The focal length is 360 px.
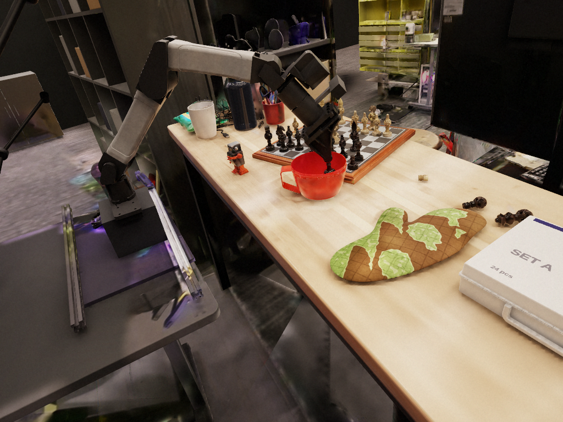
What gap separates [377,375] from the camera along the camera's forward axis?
0.522m

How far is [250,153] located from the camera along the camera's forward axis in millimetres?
1192

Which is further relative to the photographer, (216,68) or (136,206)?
(136,206)

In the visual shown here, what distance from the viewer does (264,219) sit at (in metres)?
0.846

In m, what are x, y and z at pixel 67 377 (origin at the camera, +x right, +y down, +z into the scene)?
(-0.423, 0.329, 0.702)

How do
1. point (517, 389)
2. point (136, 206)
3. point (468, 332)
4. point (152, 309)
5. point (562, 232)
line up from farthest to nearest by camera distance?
point (136, 206) → point (152, 309) → point (562, 232) → point (468, 332) → point (517, 389)

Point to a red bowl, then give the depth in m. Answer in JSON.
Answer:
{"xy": [319, 182], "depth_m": 0.838}

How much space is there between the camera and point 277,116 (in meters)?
1.380

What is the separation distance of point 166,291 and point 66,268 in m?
0.301

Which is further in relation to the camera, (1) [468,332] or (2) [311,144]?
(2) [311,144]

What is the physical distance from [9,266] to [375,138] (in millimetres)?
1168

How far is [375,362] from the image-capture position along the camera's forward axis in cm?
51.3

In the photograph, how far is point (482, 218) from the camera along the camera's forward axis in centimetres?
72.3

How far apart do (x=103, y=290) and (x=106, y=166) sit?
0.312 meters

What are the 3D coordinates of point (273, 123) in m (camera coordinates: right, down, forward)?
(-0.031, -0.344, 1.395)

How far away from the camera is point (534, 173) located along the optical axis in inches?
52.17

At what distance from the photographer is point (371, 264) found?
644 millimetres

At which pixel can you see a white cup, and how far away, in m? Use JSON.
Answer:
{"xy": [203, 113], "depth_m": 1.292}

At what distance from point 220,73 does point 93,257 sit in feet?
2.087
